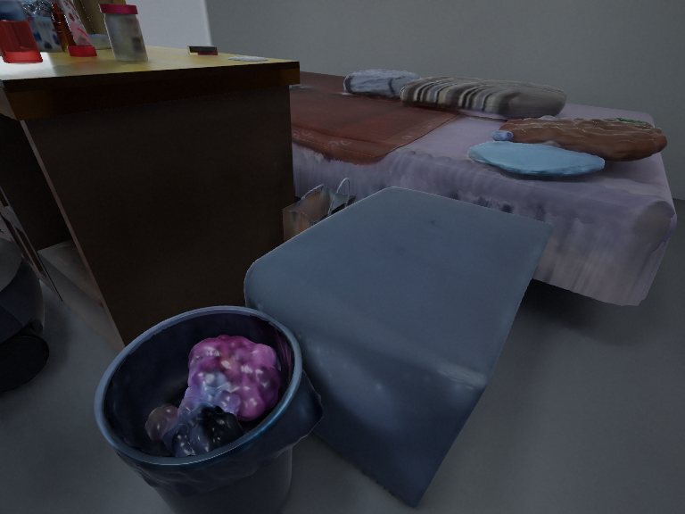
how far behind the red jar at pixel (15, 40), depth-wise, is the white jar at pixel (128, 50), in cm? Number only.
9.4
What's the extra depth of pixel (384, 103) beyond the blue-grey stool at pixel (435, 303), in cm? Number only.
116.2
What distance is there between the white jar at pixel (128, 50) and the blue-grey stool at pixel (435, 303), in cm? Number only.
77.7
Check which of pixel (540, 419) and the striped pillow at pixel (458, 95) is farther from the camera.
striped pillow at pixel (458, 95)
